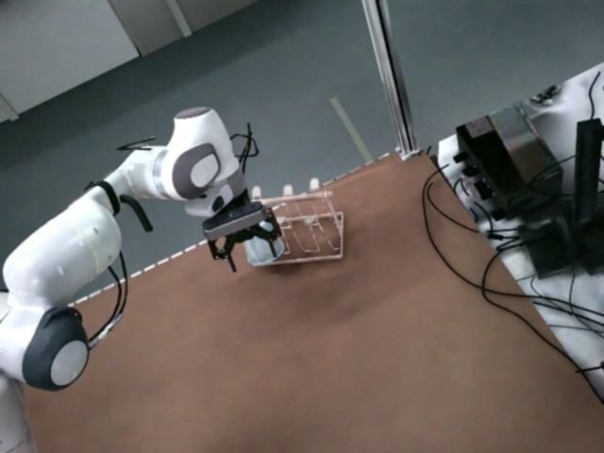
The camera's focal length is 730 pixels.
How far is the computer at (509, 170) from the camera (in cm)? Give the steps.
True size ~ 25.9 cm
Edges: (482, 117), (530, 209)
Apparent size = sqrt((530 - 482)**2 + (209 - 117)**2) = 104 px
Distance = focal length * true size / apparent size = 730 * 25.9 / 104 = 181.8 cm
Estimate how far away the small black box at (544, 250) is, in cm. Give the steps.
True size ~ 13.3 cm
Edges: (535, 222), (553, 276)
Apparent size = sqrt((553 - 535)**2 + (276 - 222)**2) = 57 px
Distance = focal length * true size / apparent size = 730 * 13.3 / 57 = 170.3 cm
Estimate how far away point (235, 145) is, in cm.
308.4
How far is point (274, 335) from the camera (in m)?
1.666
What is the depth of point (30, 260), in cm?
103.4
